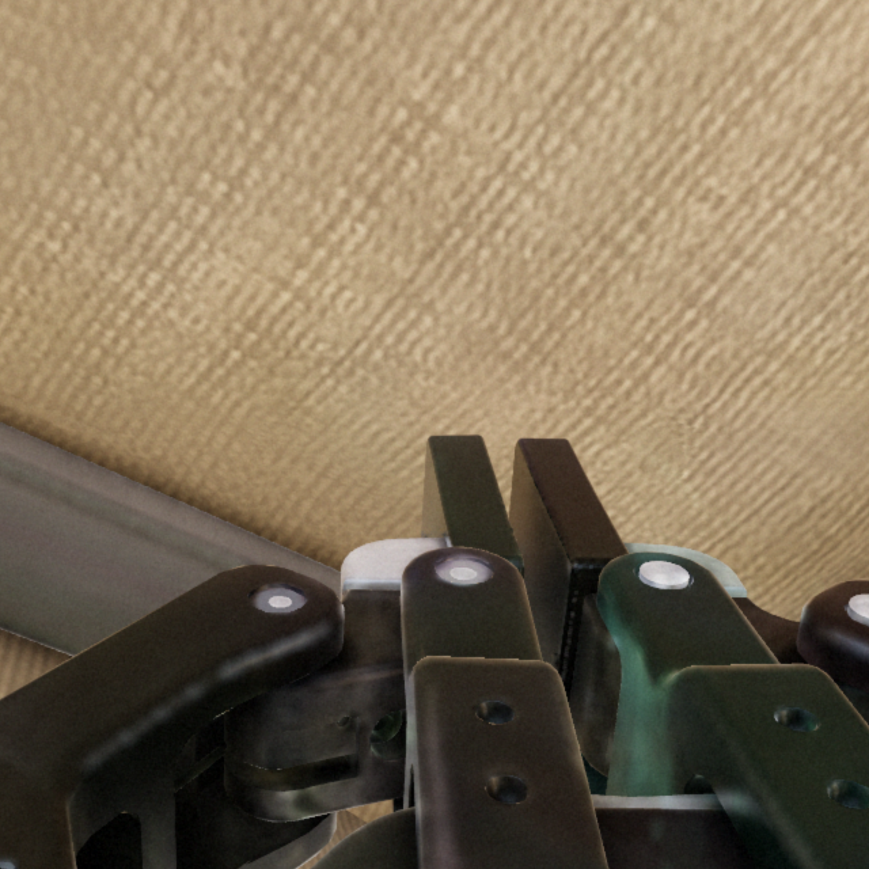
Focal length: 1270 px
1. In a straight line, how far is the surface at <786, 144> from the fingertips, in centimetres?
The surface at <786, 144> is 12.7 centimetres away.
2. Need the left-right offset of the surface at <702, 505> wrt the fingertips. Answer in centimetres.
Approximately 7.2 centimetres right.
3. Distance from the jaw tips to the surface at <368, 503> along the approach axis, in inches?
Around 5.4 inches forward.
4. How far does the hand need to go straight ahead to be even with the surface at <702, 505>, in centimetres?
12.4 centimetres or so.
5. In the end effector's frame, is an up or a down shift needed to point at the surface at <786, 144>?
Shift up.
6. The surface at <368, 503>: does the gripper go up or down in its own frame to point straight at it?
The gripper should go down.
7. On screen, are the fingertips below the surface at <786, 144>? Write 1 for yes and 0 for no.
1.
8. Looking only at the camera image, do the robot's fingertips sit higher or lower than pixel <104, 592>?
In the camera image, the robot's fingertips appear higher than pixel <104, 592>.
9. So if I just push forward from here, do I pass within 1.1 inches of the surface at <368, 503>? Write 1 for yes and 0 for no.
0
